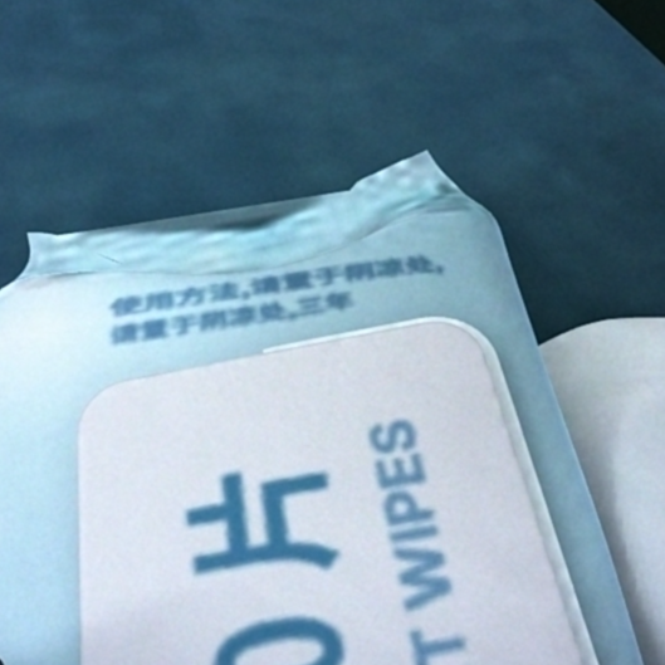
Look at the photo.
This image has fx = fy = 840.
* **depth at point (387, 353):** 0.142 m
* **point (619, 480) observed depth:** 0.145 m
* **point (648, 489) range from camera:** 0.134 m
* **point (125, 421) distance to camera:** 0.139 m
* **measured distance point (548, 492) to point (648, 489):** 0.016 m
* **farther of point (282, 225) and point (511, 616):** point (282, 225)
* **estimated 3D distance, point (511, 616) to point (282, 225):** 0.102 m
